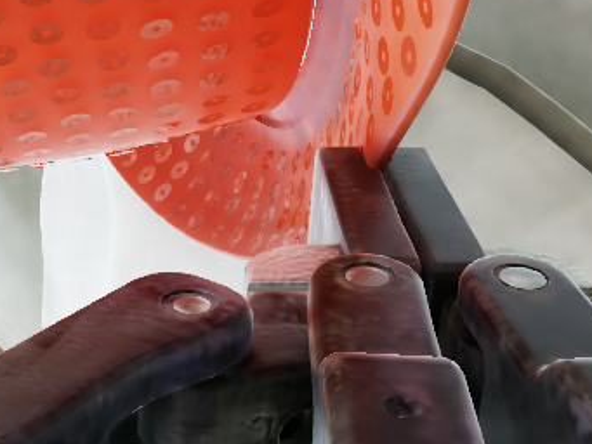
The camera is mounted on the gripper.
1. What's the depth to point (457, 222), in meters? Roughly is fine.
Looks like 0.15 m.
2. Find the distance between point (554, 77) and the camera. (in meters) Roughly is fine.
It's roughly 0.30 m from the lens.
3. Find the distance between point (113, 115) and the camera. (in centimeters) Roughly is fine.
Maybe 19 cm.
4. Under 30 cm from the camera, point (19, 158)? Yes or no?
yes
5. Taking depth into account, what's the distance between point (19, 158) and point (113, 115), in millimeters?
roughly 23 mm
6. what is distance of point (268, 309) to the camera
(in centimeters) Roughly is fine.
Approximately 13 cm.
